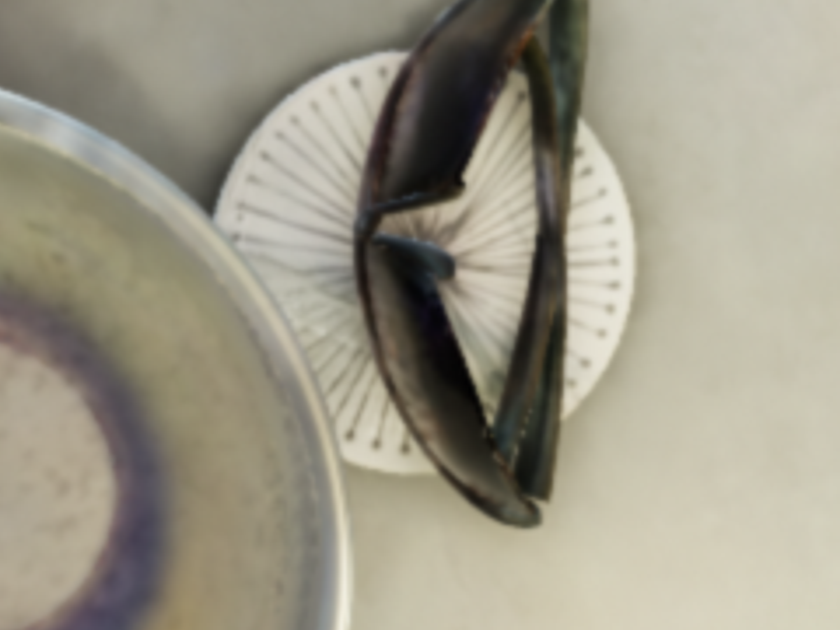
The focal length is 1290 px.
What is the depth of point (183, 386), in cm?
31.1
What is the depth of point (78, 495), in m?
0.33
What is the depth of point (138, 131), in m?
0.32
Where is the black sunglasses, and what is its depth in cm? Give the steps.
Location: (449, 418)
Endpoints: (354, 222), (566, 237)
Span in the image = sqrt((566 - 354)^2 + (237 - 222)^2) = 213 px
Real span: about 5.2 cm
Depth = focal length * real span / span in the image = 1290 * 5.2 / 213 = 31.5 cm
